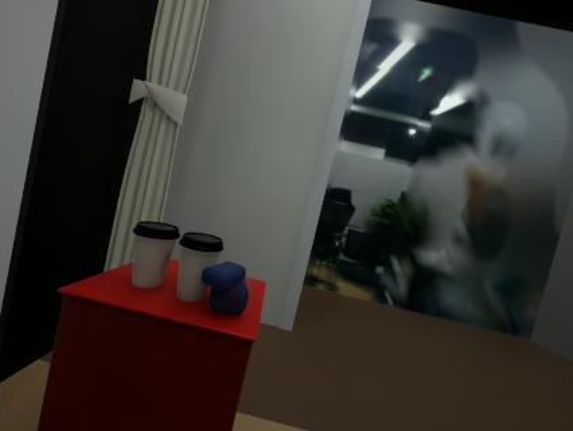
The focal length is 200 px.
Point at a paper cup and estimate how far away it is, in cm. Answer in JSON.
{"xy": [195, 248], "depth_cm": 35.2}
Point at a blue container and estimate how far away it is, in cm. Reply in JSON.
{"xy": [221, 276], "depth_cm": 31.8}
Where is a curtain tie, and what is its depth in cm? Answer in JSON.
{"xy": [139, 88], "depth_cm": 96.7}
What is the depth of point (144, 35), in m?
0.97
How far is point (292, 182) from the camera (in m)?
1.41
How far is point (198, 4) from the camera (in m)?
1.04
